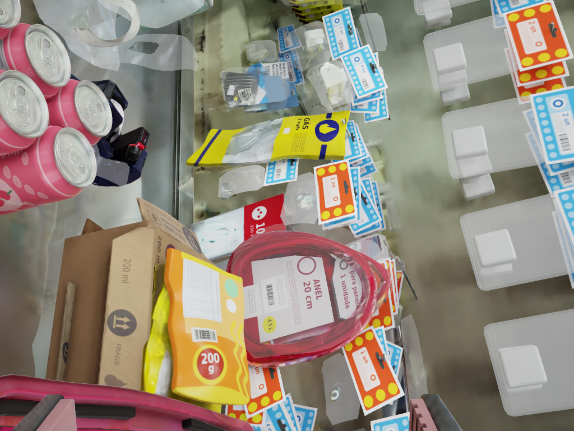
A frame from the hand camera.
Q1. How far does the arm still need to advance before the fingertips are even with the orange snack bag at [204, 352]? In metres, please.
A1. 0.40

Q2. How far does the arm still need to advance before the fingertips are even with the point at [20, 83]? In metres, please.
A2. 0.31

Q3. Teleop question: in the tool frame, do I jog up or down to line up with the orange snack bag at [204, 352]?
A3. down

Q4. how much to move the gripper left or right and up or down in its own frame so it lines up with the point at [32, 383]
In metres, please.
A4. left 0.15, down 0.09

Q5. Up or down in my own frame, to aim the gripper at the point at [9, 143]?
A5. up

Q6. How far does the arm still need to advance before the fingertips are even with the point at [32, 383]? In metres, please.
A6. 0.18

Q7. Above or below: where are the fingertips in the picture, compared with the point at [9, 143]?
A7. below

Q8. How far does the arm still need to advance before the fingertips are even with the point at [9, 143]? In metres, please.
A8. 0.29

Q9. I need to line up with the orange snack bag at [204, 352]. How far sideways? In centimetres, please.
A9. left 8

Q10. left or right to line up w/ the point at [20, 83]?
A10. left

